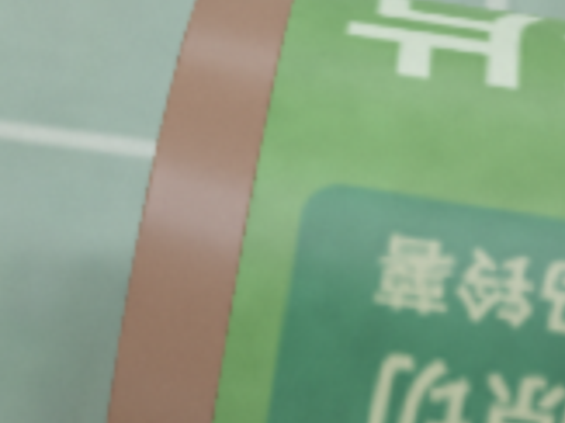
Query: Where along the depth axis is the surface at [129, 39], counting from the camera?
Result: 9.5 inches
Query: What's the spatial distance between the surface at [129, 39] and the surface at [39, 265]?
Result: 1.6 inches
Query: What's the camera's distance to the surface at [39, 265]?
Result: 8.5 inches
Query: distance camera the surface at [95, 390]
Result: 8.1 inches
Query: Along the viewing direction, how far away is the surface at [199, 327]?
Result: 5.3 inches
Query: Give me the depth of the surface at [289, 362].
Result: 5.3 inches
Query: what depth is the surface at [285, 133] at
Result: 5.5 inches
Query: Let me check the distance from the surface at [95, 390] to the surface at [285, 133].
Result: 2.9 inches
